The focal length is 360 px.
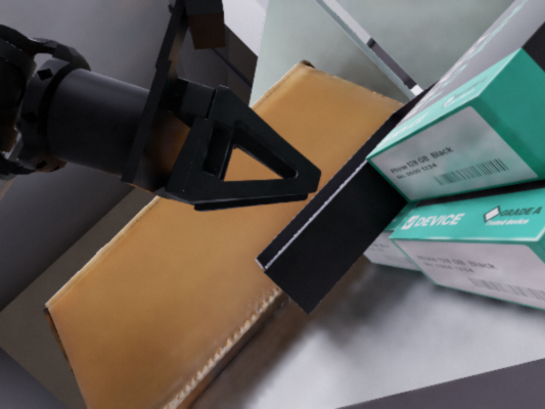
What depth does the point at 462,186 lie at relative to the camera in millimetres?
165

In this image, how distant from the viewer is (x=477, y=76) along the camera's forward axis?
145 millimetres

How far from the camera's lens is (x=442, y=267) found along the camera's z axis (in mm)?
179

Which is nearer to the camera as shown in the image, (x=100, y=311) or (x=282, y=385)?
(x=282, y=385)

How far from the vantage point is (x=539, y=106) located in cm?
12.1

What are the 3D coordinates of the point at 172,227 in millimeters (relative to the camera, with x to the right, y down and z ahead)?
(-110, 26, 400)

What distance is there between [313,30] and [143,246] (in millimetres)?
372

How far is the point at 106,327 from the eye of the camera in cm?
36.6

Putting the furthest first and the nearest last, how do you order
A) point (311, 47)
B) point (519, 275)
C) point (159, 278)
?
point (311, 47) > point (159, 278) > point (519, 275)

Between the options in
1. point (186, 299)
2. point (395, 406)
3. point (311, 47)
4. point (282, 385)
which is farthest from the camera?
point (311, 47)

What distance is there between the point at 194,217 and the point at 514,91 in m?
0.327

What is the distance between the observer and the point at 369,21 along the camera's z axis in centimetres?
41.7

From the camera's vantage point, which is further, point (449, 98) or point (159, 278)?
point (159, 278)

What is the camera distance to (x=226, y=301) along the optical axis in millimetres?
329

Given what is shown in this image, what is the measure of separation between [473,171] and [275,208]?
0.751 ft

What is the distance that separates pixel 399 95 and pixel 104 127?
0.395 meters

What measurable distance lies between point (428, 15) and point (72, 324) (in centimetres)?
48.7

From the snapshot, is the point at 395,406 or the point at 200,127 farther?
the point at 200,127

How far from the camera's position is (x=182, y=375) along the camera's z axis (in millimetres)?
309

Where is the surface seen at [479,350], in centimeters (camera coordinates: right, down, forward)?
(8.7, 6.2, 14.8)

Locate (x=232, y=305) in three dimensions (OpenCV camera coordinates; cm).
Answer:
(-3.6, 9.1, 32.5)

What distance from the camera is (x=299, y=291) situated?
0.218m

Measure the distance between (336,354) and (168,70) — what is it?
0.205 meters
